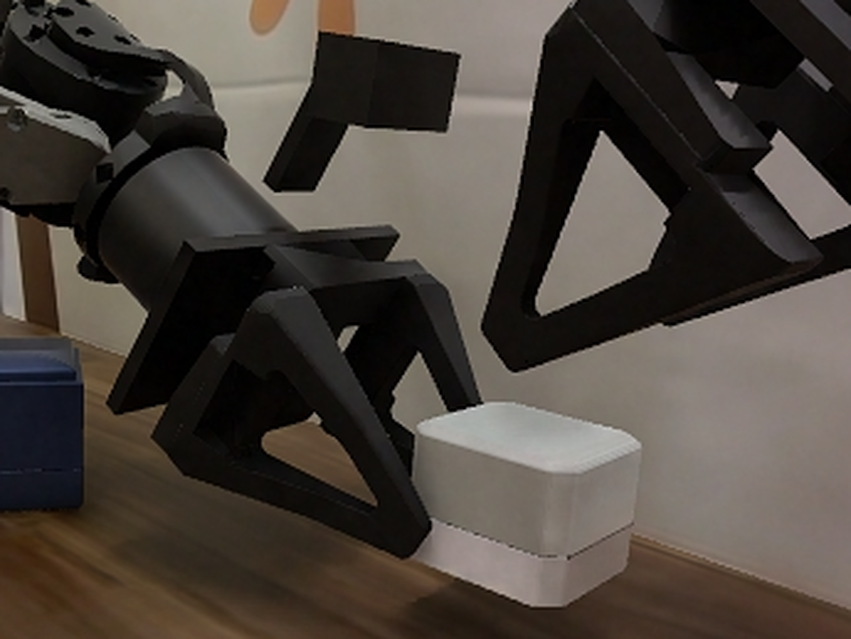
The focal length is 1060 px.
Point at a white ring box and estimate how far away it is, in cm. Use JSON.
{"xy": [529, 514], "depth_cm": 27.1}
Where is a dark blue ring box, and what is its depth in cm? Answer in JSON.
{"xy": [28, 452], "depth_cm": 37.3}
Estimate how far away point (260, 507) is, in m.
0.398
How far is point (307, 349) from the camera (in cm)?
29.2
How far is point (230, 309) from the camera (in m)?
0.334
